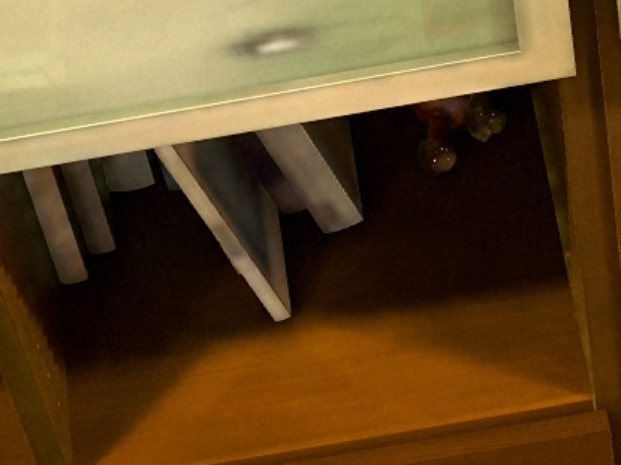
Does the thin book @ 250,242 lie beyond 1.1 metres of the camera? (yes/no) Yes
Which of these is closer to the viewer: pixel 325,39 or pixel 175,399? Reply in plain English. It looks like pixel 325,39 is nearer.
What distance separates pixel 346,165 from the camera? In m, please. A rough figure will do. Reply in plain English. The camera is 2.0 metres from pixel 346,165.
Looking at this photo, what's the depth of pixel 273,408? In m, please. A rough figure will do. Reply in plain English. The camera is 2.0 metres from pixel 273,408.
